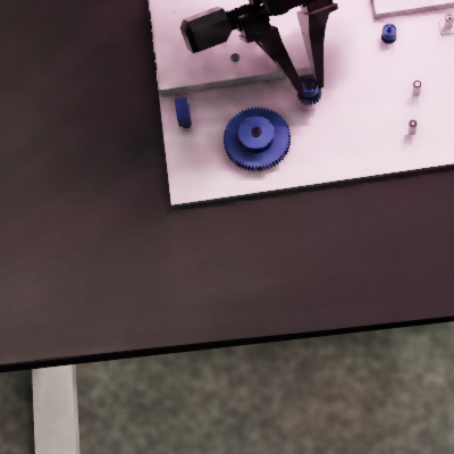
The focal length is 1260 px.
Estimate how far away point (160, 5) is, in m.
1.225
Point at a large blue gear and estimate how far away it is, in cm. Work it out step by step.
Position in the image: (243, 133)
Endpoints: (223, 139), (290, 139)
Span in pixels = 290 − 223 = 67 px
Physical span ≈ 6.2 cm
Distance = focal length × physical span ÷ span in pixels = 1260 × 6.2 ÷ 67 = 116.6 cm
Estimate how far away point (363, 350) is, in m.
1.924
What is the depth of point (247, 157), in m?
1.164
